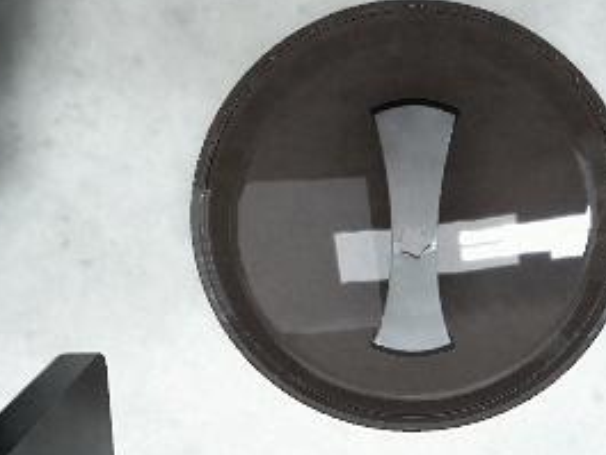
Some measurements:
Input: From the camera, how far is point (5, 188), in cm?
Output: ~25.0cm.
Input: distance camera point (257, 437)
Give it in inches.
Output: ~10.2in.
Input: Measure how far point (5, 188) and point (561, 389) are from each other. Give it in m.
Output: ~0.155m.
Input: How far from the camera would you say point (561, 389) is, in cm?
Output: ~24.7cm.
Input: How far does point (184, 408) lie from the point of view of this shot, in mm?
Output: ~259mm.
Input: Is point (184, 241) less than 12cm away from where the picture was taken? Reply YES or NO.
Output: NO.
